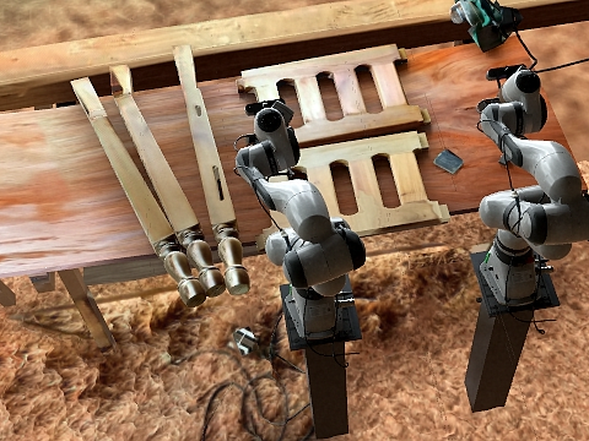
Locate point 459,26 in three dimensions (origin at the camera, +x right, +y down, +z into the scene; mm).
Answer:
(664, -783, 3787)

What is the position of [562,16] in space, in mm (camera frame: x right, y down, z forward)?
(1091, -832, 3828)

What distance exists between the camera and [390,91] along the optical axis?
3.510 meters

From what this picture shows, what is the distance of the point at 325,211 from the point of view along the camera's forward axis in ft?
7.927

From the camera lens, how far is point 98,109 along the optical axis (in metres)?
3.507

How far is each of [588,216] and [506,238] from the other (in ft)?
1.526

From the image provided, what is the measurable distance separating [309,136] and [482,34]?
31.79 inches

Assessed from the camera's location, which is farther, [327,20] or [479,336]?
[327,20]

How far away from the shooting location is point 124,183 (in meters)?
3.297

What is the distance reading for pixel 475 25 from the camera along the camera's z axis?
363.2 cm

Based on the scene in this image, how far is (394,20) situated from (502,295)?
1293mm

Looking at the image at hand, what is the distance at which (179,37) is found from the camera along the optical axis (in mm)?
3736

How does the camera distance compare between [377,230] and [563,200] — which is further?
[377,230]

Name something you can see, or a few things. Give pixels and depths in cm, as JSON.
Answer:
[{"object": "light wooden slatted panel", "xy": [392, 86], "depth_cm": 352.3}, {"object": "turned wooden furniture leg", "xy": [136, 199], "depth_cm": 325.2}, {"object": "blue-grey sandpaper sheet", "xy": [453, 161], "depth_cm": 335.2}]

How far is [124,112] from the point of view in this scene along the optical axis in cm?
348.6

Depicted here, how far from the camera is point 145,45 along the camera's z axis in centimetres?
372.2

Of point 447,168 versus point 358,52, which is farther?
point 358,52

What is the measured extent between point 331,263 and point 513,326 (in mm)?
1067
